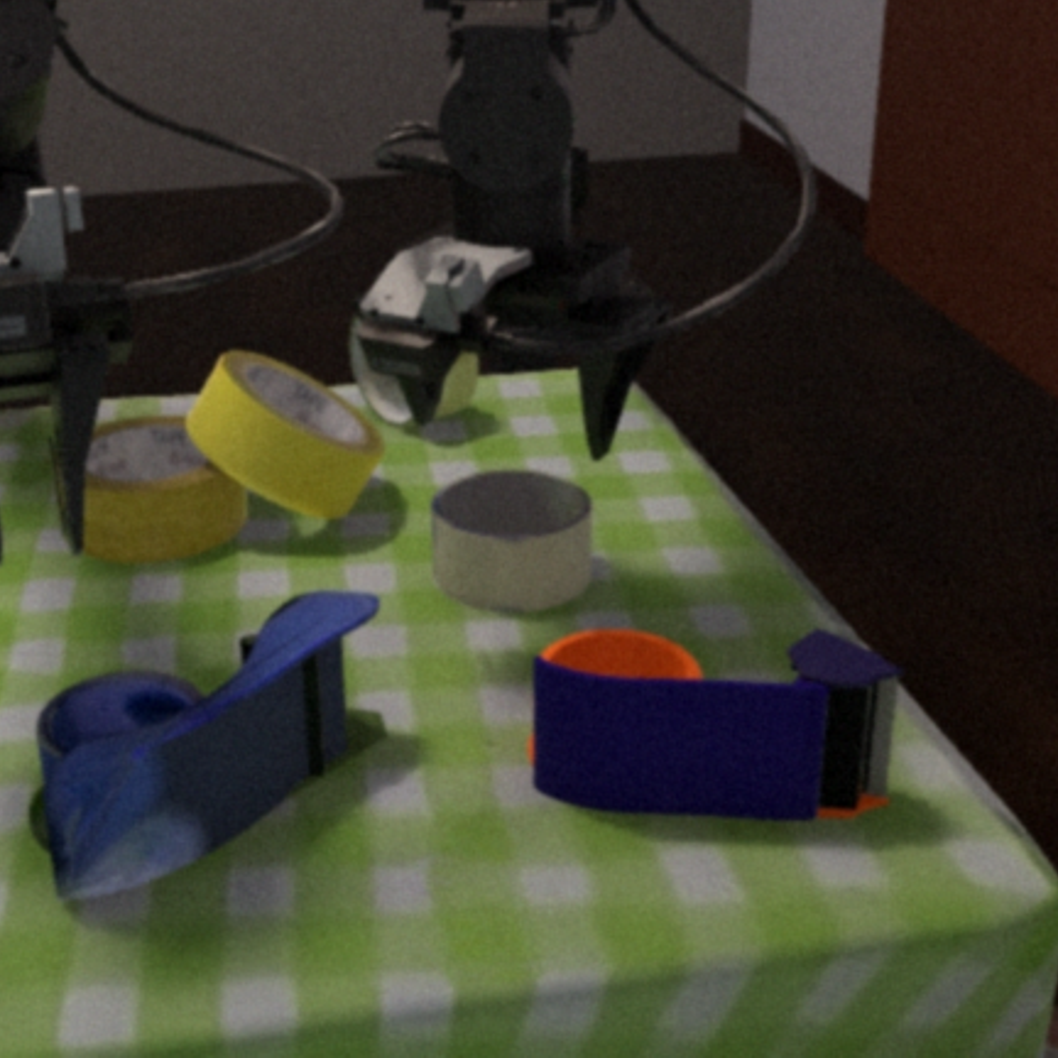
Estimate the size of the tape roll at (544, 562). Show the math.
True size ≈ 8.4 cm
Edges: (431, 541), (592, 541)
Apparent size = 592 − 431 = 161 px
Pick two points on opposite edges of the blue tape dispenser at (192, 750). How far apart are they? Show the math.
True size ≈ 14.4 cm
Edges: (29, 814), (345, 690)
Apparent size = √((345 − 29)² + (814 − 690)²) = 339 px
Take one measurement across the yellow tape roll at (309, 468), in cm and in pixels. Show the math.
True size ≈ 10.5 cm
Edges: (203, 389), (366, 482)
Apparent size = √((366 − 203)² + (482 − 389)²) = 188 px
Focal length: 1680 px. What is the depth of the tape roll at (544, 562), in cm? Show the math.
Depth = focal length × true size / apparent size = 1680 × 8.4 / 161 = 87.7 cm
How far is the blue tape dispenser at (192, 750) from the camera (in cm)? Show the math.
Depth = focal length × true size / apparent size = 1680 × 14.4 / 339 = 71.4 cm
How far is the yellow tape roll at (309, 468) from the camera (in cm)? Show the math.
Depth = focal length × true size / apparent size = 1680 × 10.5 / 188 = 93.8 cm
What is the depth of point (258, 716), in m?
0.693
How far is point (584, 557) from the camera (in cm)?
87.3
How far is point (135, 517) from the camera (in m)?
0.915
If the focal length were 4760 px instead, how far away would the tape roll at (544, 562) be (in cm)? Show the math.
Depth = focal length × true size / apparent size = 4760 × 8.4 / 161 = 248.3 cm
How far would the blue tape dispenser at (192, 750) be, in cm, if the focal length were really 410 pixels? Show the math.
Depth = focal length × true size / apparent size = 410 × 14.4 / 339 = 17.4 cm
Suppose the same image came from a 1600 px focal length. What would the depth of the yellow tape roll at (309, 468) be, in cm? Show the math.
Depth = focal length × true size / apparent size = 1600 × 10.5 / 188 = 89.4 cm
